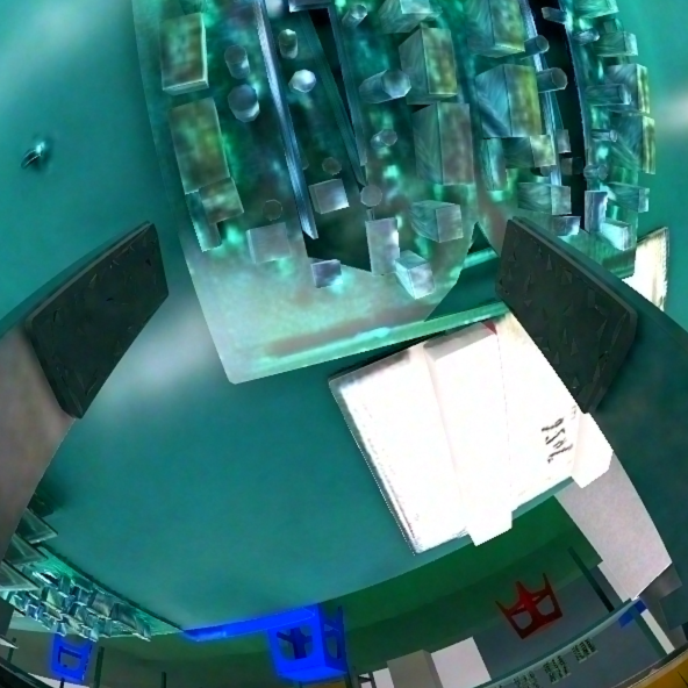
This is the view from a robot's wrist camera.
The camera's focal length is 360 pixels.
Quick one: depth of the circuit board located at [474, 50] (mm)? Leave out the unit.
77
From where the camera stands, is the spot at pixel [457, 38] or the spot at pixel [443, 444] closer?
spot at pixel [457, 38]
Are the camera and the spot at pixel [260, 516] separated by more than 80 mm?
yes
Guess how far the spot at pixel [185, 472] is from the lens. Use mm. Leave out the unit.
154
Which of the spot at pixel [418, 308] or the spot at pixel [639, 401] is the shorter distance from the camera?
spot at pixel [639, 401]
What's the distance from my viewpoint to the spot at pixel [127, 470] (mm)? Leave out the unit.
148
